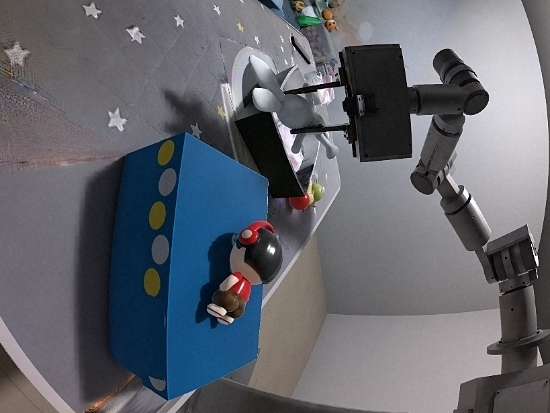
Between the white plush rabbit at (278, 102) and the spot at pixel (13, 266), the object deeper in the scene is the white plush rabbit at (278, 102).
Measured from the camera, the spot at pixel (283, 204) is 58.2 centimeters away.
As far as I can tell, the spot at pixel (359, 96) is 29.9 centimeters from the camera.
The spot at pixel (1, 92) sits 10.9 centimeters from the camera.
The 3D distance between the white plush rabbit at (278, 102) and the spot at pixel (449, 81) comes to 29.3 centimeters.
Along the camera's viewing axis, the spot at pixel (449, 81) is 32.3 centimeters out.
The distance between the lens and the spot at pixel (222, 155) is 23.8 centimeters.
Seen from the camera, the spot at pixel (270, 107) lies at a depth of 31.8 centimeters.
